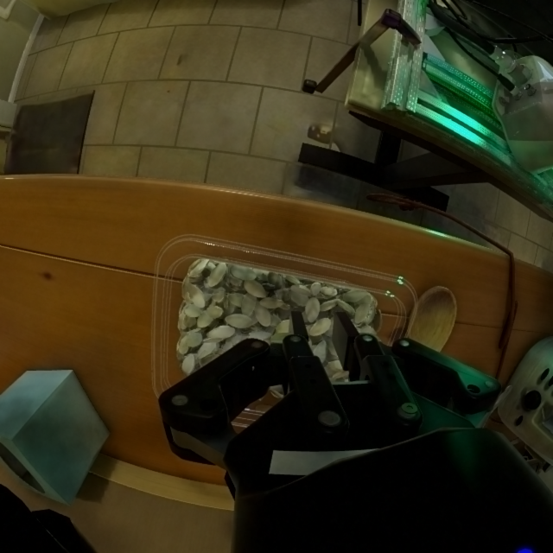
| distance camera to the point at [242, 38] | 86.7 cm |
| camera distance the power cord at [402, 203] minus the clear plastic container at [182, 246] | 26.7 cm |
| est. distance the power cord at [402, 203] to the point at [524, 228] | 137.5 cm |
| the clear plastic container at [182, 246]–the point at [371, 264] distance | 16.0 cm |
